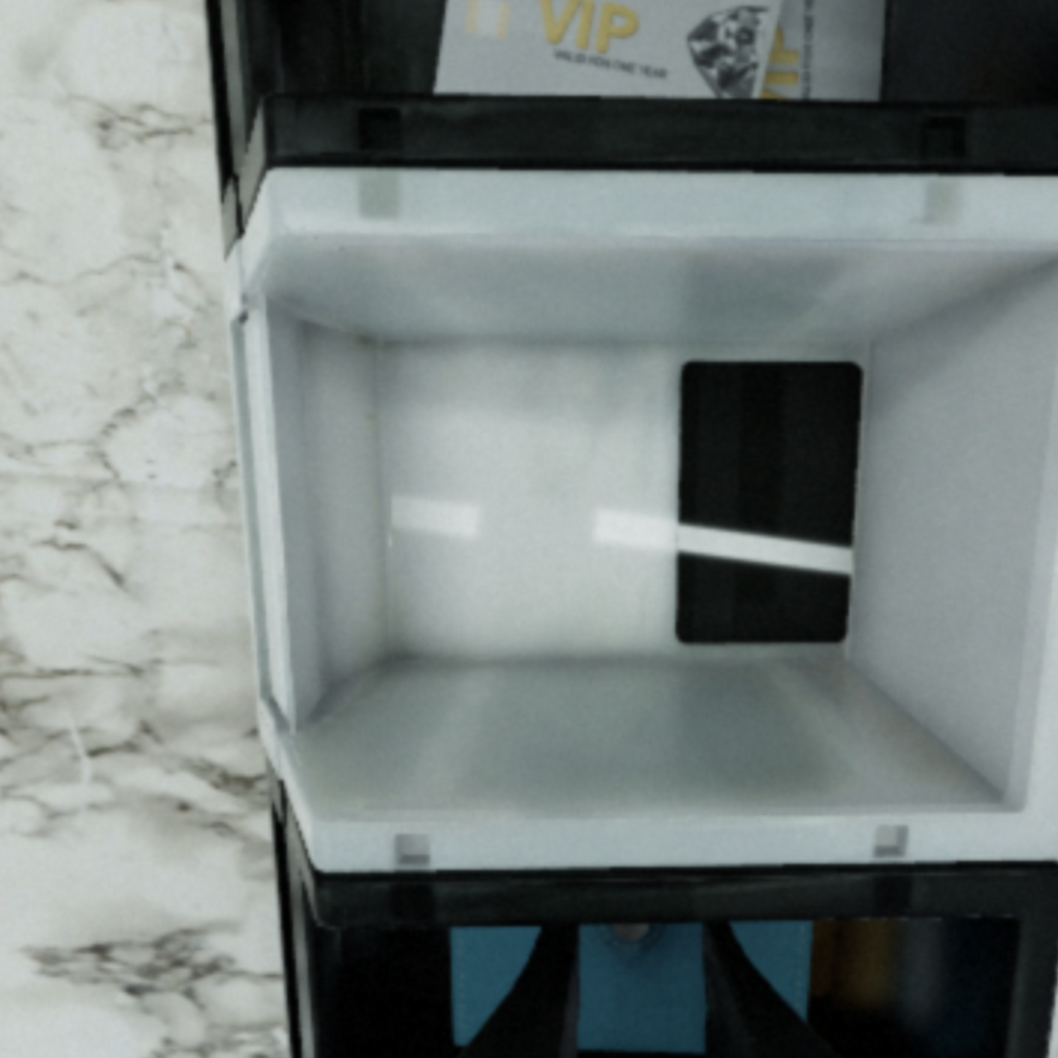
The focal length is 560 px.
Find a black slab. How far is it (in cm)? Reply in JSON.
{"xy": [739, 470], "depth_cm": 17.0}
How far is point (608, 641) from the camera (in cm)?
17.8
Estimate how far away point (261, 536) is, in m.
0.14
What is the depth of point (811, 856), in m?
0.10
